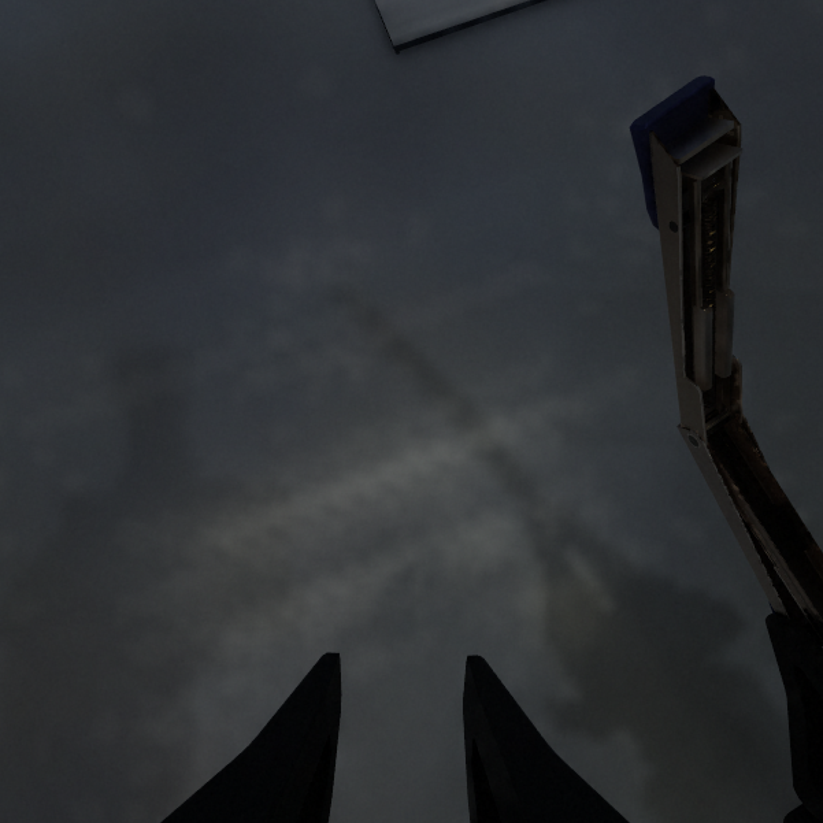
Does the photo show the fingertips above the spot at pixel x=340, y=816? Yes.
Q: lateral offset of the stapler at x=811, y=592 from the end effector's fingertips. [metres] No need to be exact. Right: 0.12 meters.
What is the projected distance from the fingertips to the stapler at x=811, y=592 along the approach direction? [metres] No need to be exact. Roughly 0.05 meters.
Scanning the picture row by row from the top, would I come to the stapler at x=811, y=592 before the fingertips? Yes.
